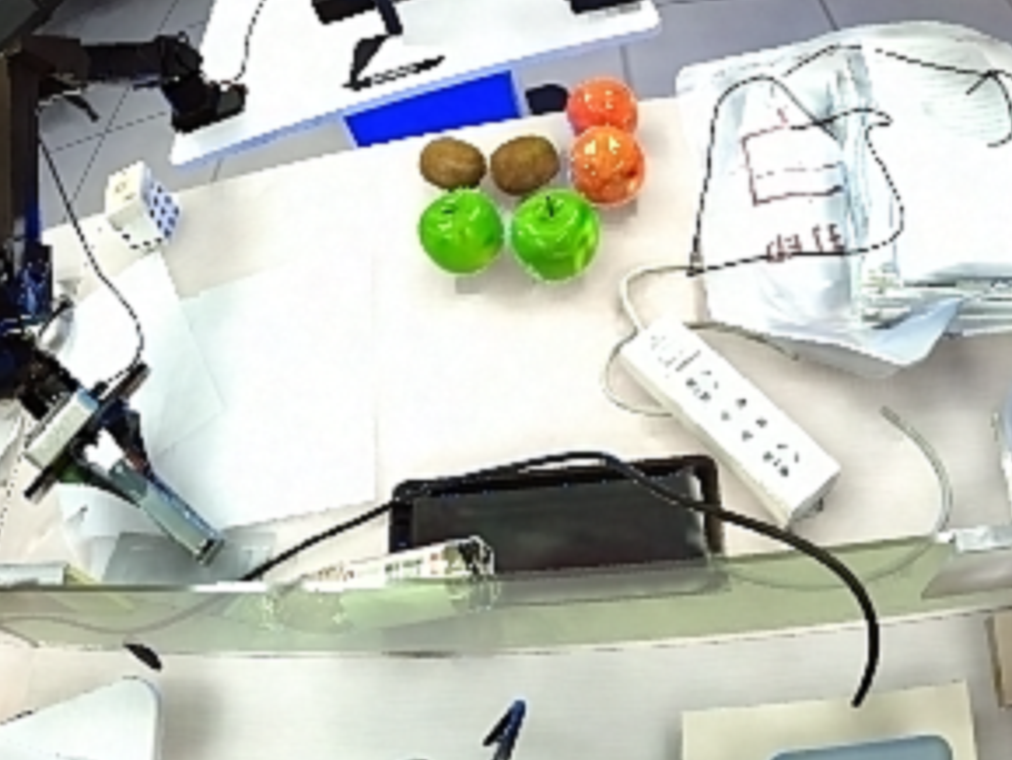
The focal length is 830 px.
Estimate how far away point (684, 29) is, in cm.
207.9
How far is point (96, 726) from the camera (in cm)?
59.0
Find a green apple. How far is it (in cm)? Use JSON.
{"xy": [460, 239], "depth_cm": 72.9}
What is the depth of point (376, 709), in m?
0.599
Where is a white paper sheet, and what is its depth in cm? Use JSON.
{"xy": [267, 432], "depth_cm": 75.1}
